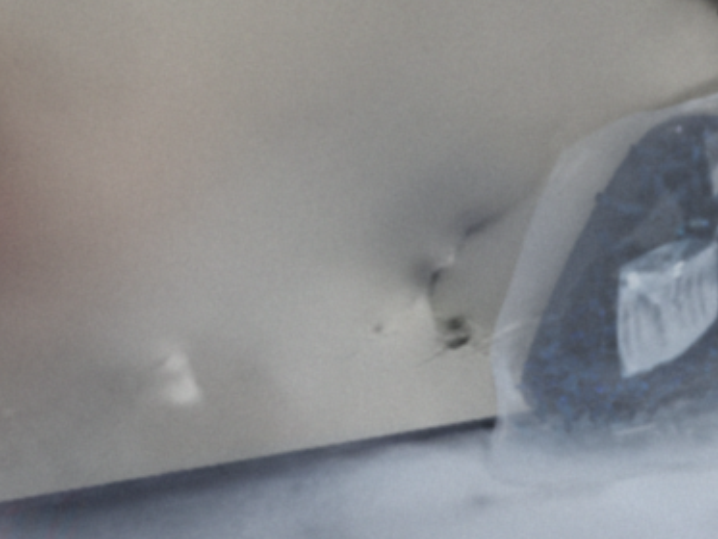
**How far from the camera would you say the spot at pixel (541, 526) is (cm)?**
about 38.9 centimetres

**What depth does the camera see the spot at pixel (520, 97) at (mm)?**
about 346 millimetres

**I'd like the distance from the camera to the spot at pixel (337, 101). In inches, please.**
about 13.9 inches

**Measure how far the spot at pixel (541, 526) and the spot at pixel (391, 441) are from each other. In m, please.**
about 0.092 metres

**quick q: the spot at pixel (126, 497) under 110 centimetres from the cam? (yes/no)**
yes

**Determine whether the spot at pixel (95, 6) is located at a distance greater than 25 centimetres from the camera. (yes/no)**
yes

